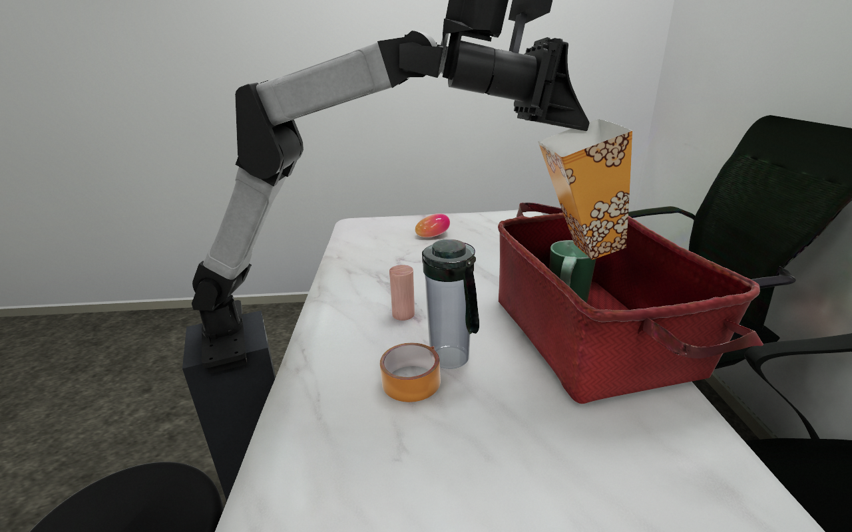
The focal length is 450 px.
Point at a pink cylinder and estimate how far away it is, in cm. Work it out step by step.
Pixel: (396, 276)
Edges: (400, 264), (404, 320)
Span in pixels = sqrt((404 - 400)^2 + (320 - 264)^2) = 56 px
Real span: about 10.9 cm
Distance = focal length * real span / span in pixels = 450 * 10.9 / 56 = 87.6 cm
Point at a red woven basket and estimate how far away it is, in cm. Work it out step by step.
Pixel: (671, 293)
Edges: (499, 303), (751, 301)
Span in pixels = sqrt((751 - 499)^2 + (303 - 301)^2) = 252 px
Real span: about 40.3 cm
Distance = focal length * real span / span in pixels = 450 * 40.3 / 252 = 72.0 cm
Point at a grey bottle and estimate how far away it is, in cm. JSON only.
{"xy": [456, 269], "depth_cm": 65.4}
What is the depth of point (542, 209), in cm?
98.2
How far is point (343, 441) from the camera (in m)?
0.615
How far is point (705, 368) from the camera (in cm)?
68.5
